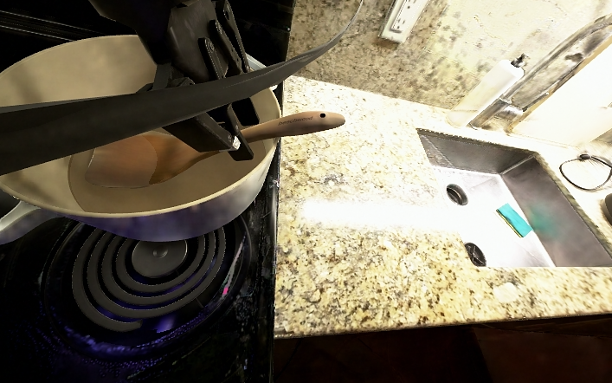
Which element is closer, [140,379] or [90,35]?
[140,379]

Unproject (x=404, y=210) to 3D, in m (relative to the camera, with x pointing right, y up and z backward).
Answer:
(0.213, -0.041, -0.433)

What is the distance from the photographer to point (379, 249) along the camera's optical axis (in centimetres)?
37.7

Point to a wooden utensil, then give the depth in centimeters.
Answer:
(300, 121), 20.6 centimeters

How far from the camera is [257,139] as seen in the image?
225 millimetres

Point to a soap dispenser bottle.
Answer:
(505, 75)

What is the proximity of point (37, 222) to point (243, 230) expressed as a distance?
17.2cm

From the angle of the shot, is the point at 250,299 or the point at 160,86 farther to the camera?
the point at 250,299

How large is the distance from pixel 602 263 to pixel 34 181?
1.14m

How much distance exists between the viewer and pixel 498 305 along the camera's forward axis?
1.228 feet

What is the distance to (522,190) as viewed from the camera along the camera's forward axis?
735mm

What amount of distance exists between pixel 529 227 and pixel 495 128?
36.4cm

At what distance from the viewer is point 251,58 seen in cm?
29.2

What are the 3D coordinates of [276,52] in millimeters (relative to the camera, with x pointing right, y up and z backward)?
(-65, 314, -457)

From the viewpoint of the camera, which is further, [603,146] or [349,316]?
[603,146]

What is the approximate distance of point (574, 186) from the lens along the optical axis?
633mm

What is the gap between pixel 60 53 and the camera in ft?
0.71

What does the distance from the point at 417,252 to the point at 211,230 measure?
14.36 inches

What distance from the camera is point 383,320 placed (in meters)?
0.32
